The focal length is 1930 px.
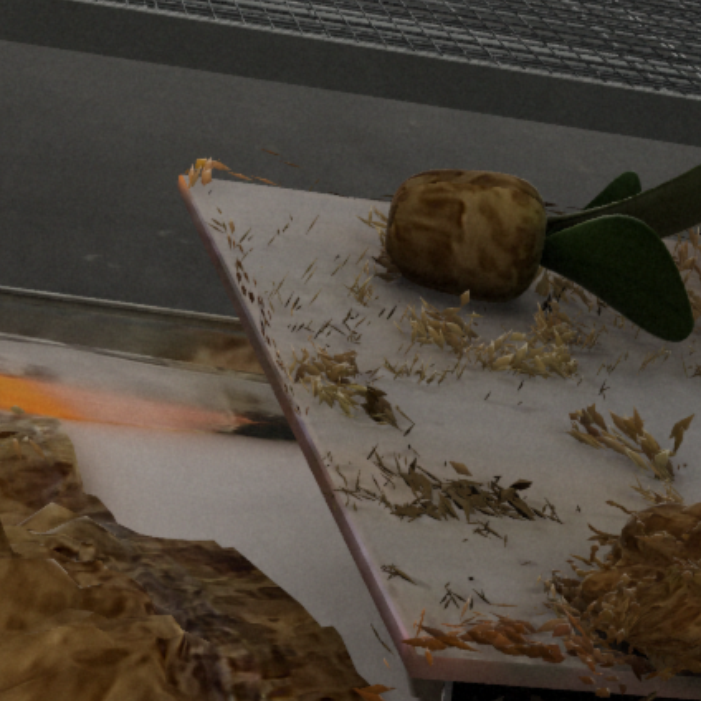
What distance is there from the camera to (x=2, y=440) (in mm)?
637

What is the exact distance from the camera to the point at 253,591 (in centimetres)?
49.0

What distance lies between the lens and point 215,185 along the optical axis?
63.9cm

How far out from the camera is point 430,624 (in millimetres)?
383

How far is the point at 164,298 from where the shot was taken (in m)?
2.523

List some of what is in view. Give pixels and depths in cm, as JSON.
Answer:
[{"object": "orchid seedling", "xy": [505, 240], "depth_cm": 56.6}]

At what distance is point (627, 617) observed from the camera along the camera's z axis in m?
0.381

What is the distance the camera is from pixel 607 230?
55.8cm

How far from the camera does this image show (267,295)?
549 mm
